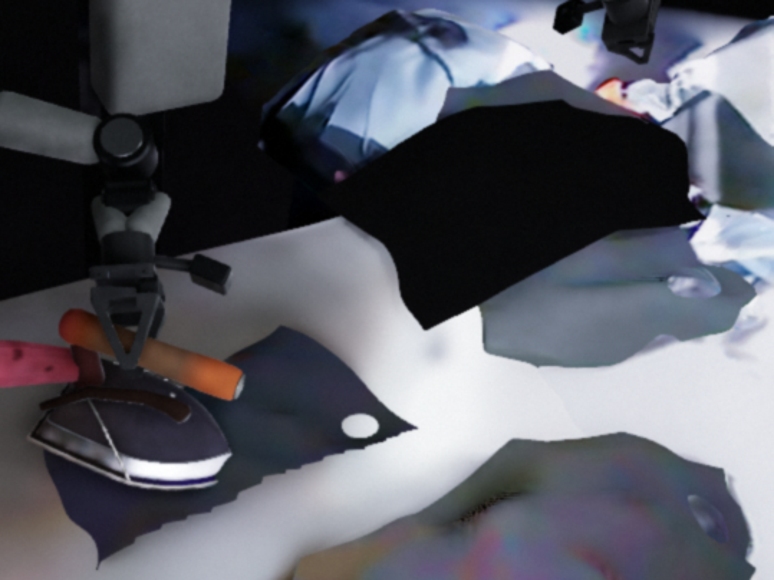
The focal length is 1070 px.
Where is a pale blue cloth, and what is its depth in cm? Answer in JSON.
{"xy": [392, 76], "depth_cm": 170.0}
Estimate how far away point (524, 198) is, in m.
1.501
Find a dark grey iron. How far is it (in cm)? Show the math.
Position in the image: (144, 447)
Edges: (112, 478), (163, 341)
Apparent size = √((163 - 112)² + (478 - 341)²) = 146 px
True size ≈ 15.8 cm
Depth = focal length · true size / apparent size = 1070 · 15.8 / 146 = 115.8 cm
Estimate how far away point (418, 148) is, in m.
1.596
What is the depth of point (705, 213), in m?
1.612
